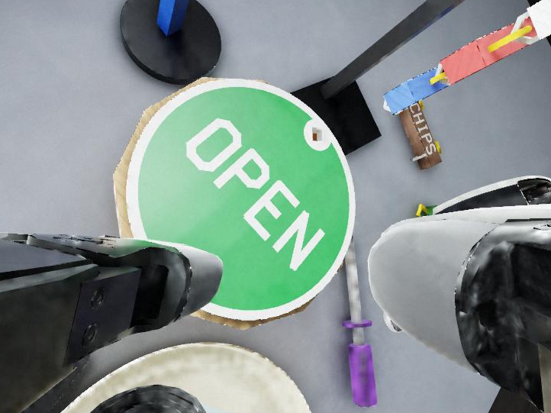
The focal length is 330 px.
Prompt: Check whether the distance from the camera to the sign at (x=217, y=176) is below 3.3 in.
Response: No.

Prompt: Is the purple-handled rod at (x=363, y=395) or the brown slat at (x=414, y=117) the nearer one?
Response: The purple-handled rod.

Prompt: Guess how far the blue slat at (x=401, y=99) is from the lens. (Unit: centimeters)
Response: 20.6 cm.

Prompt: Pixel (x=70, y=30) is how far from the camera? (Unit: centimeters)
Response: 23.1 cm.

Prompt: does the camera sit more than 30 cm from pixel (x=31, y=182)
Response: No.

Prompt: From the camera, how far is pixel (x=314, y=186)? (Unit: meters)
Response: 0.204 m.

